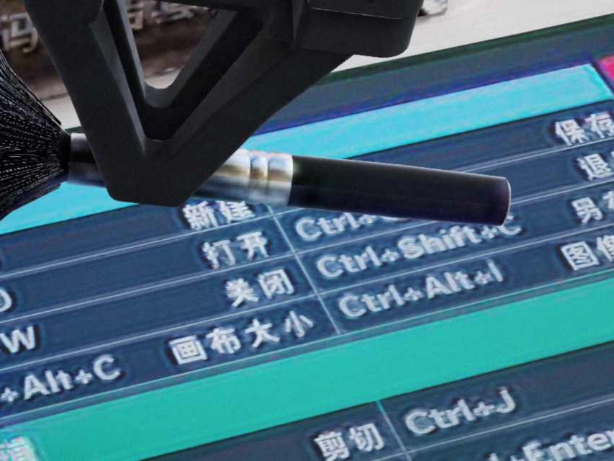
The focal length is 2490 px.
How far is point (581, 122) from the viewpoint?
0.650 meters

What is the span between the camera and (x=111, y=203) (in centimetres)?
61.8

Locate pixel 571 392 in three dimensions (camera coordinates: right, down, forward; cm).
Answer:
(6.1, 3.8, 57.8)

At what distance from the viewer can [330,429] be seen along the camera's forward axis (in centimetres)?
56.5

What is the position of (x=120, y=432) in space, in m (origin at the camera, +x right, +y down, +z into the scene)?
(-0.042, 0.046, 0.561)

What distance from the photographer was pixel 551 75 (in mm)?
664

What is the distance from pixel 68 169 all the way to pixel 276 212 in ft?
0.469

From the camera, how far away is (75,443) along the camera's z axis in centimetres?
55.8

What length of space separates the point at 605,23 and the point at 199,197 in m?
0.225

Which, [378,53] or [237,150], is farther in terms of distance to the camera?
[237,150]

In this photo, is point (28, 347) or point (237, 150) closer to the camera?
point (237, 150)

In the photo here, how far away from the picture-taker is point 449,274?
0.605 m

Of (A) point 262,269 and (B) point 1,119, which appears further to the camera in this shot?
(A) point 262,269

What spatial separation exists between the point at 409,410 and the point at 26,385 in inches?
3.47

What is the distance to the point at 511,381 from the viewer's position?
58.0 cm

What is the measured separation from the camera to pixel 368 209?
49.1 centimetres

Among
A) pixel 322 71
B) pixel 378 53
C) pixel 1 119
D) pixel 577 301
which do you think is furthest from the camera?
pixel 577 301

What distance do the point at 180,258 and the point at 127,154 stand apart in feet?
0.444

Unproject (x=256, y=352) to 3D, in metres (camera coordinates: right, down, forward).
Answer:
(-0.012, 0.029, 0.582)

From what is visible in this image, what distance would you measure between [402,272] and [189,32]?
0.096 metres

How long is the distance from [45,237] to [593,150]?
0.144 meters

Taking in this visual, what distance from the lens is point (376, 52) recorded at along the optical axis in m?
0.412

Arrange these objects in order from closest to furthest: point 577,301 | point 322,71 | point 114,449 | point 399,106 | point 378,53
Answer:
point 378,53
point 322,71
point 114,449
point 577,301
point 399,106
